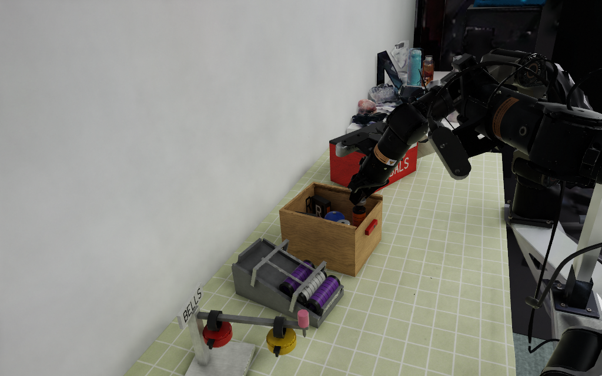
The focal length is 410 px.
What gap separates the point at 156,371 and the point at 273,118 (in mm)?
658

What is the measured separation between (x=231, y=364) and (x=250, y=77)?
61.5cm

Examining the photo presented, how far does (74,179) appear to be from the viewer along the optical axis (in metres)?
0.559

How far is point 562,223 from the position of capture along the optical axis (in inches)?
86.04

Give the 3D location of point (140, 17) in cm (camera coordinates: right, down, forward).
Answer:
(-24.6, -26.2, 63.2)

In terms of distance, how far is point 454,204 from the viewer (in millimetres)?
1127

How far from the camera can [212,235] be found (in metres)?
0.890

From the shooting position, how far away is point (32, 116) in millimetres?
495

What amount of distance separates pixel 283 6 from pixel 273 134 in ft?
1.086

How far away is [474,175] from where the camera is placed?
4.178 ft

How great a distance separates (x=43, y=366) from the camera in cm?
55.0

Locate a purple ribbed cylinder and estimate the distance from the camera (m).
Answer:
(321, 298), 0.758 m

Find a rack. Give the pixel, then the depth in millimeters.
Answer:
[256,277], 789 millimeters

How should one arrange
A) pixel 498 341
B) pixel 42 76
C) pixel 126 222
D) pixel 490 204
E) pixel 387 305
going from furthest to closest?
1. pixel 490 204
2. pixel 387 305
3. pixel 498 341
4. pixel 126 222
5. pixel 42 76

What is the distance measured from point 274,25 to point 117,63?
20.86 inches

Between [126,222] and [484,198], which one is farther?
[484,198]

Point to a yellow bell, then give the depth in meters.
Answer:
(286, 343), 0.613 meters

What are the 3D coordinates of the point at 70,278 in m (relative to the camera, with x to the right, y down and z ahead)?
(-0.320, 0.126, 0.572)

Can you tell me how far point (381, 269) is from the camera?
0.894 meters

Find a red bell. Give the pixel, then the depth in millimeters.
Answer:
(216,336), 634 millimeters
